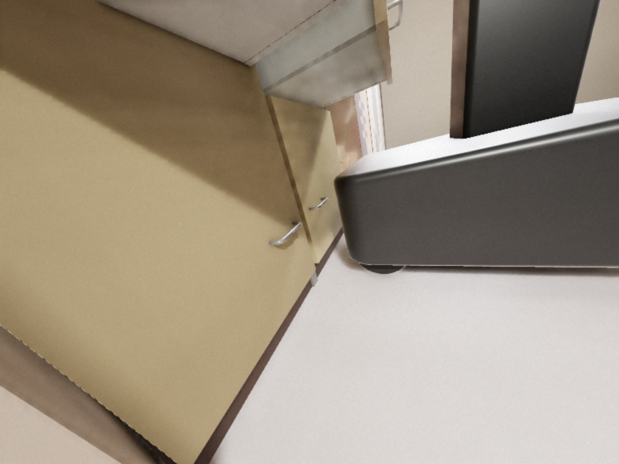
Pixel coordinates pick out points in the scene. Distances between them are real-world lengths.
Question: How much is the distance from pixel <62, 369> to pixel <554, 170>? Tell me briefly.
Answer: About 609 mm, straight-line.

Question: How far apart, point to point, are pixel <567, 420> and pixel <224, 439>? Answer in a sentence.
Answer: They're about 471 mm apart.

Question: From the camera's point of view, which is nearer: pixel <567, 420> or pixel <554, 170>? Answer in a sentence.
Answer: It looks like pixel <567, 420> is nearer.

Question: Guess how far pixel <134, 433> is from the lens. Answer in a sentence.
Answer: Its depth is about 329 mm.

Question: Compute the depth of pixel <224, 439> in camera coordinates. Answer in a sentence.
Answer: Pixel <224, 439> sits about 289 mm away.

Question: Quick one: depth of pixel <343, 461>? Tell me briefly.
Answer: 238 mm, roughly.

